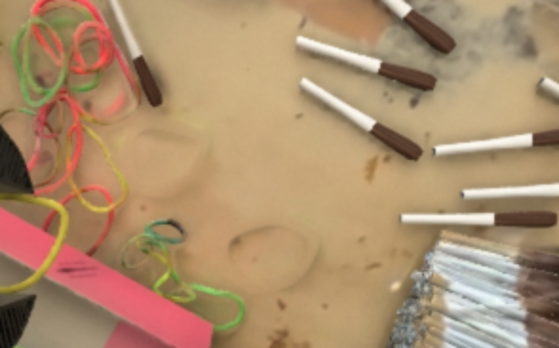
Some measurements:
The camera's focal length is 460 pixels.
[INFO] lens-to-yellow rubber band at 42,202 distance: 6 inches
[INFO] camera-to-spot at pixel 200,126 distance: 10 inches
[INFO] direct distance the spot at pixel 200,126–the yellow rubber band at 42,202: 4 inches
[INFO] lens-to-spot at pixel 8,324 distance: 5 inches
